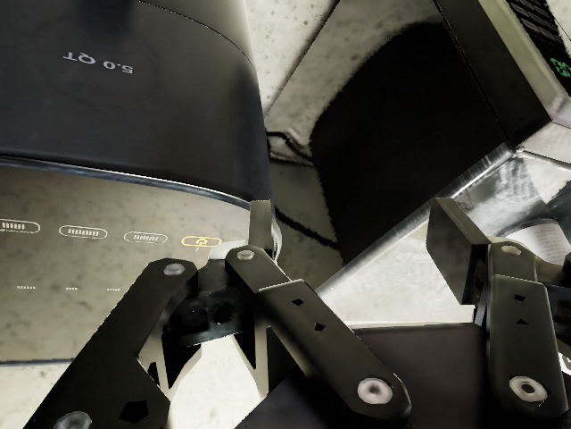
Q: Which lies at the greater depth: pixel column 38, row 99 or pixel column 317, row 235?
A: Pixel column 317, row 235.
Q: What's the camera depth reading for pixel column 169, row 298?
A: About 10.5 cm.
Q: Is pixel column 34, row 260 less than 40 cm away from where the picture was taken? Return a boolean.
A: True
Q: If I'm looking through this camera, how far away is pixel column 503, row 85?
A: About 27.7 cm.
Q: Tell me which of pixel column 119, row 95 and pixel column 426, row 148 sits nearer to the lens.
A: Pixel column 119, row 95.
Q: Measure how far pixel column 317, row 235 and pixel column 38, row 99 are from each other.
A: About 28.1 cm.
